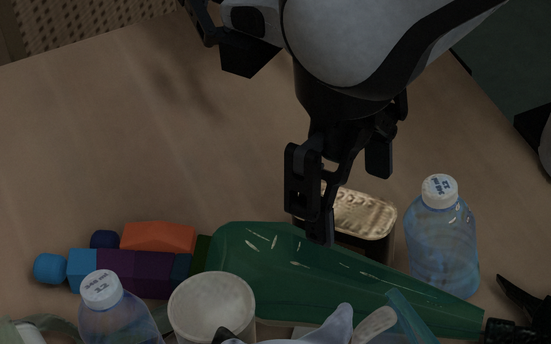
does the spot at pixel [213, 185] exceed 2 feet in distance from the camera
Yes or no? Yes.
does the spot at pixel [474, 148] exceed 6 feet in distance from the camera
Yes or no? No.
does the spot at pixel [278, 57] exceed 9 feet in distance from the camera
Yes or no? No.
